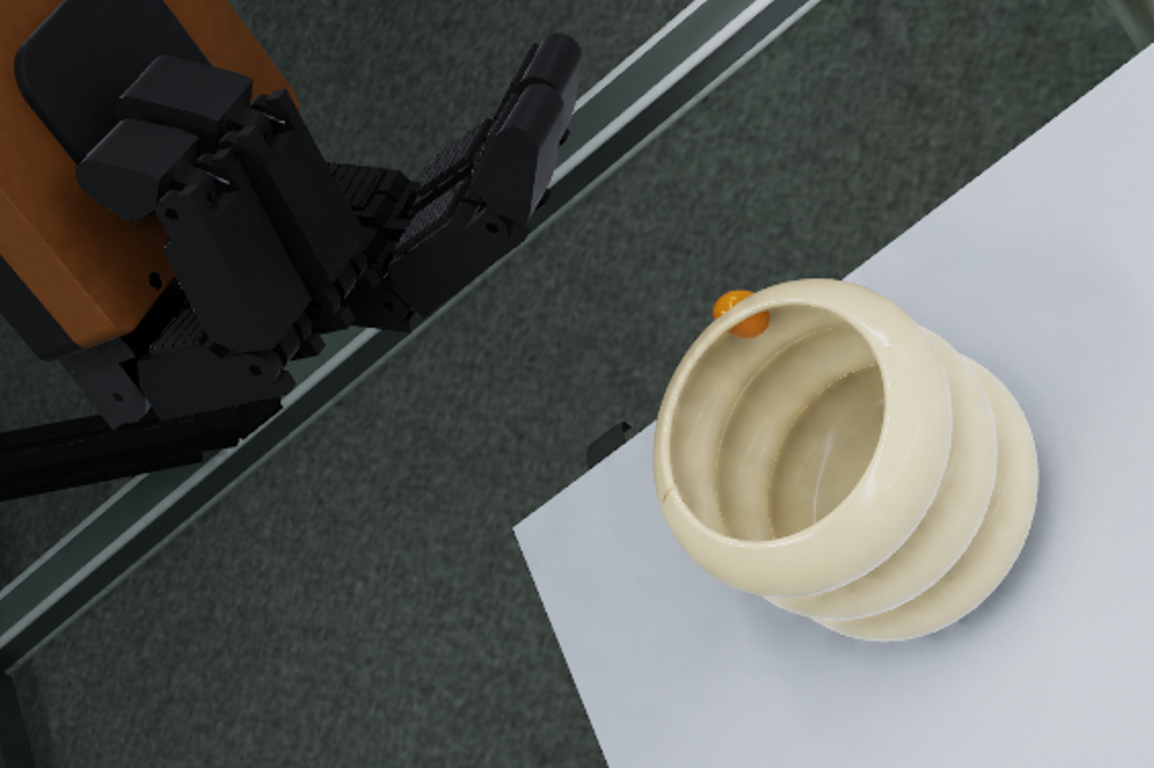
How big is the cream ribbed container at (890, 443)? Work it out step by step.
Physical size ~ 12.9 cm
Edges: (674, 374), (1022, 548)
Size in pixels = sqrt((1022 - 674)**2 + (548 - 374)**2) = 389 px
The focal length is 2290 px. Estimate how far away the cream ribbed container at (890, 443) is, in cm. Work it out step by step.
Depth = focal length * physical size / size in pixels = 2290 * 12.9 / 389 = 75.9 cm
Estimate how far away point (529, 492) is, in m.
1.737
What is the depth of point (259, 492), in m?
1.891
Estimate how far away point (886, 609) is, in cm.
74.8
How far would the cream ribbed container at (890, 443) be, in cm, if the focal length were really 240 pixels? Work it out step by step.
Depth = focal length * physical size / size in pixels = 240 * 12.9 / 389 = 8.0 cm
